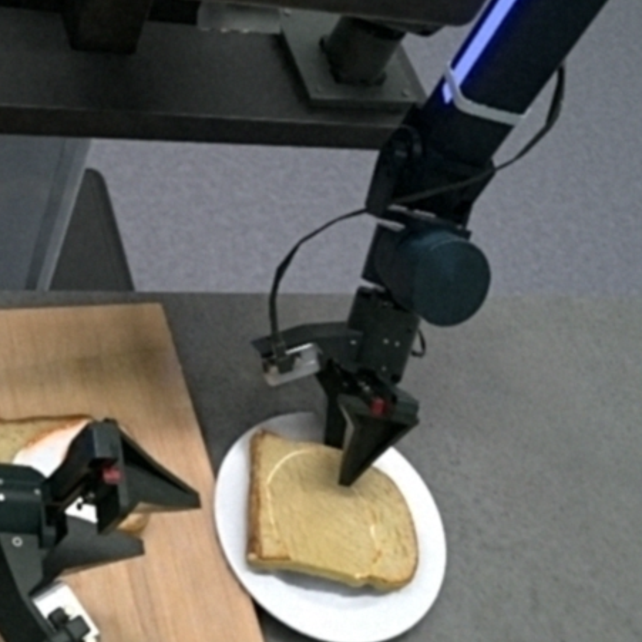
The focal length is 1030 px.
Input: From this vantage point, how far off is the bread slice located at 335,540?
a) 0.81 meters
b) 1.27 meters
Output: a
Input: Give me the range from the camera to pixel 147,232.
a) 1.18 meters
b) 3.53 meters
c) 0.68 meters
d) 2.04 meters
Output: d
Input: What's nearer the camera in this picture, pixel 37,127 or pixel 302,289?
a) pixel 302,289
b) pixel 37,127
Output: b
